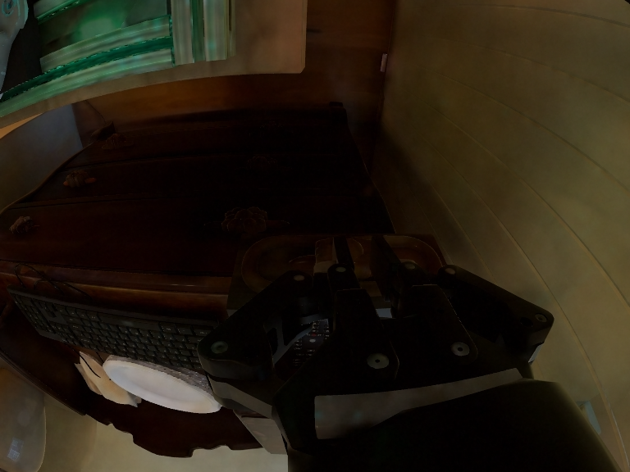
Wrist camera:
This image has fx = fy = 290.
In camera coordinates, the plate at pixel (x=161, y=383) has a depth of 48.4cm.
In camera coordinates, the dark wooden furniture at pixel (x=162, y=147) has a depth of 74.9cm.
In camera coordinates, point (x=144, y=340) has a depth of 36.1cm.
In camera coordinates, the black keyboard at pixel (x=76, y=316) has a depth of 33.5cm.
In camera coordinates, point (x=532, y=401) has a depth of 3.4cm.
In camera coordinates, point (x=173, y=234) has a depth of 41.1cm.
